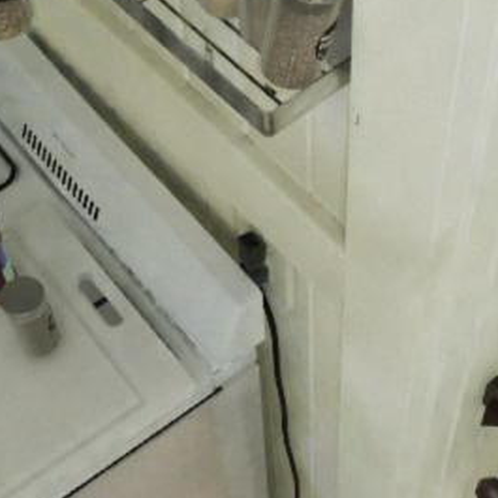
To grasp the spice jar @ (x=17, y=305), the gripper must open about 4.1 centimetres.
From the lens, the spice jar @ (x=17, y=305) is about 109.9 centimetres away.
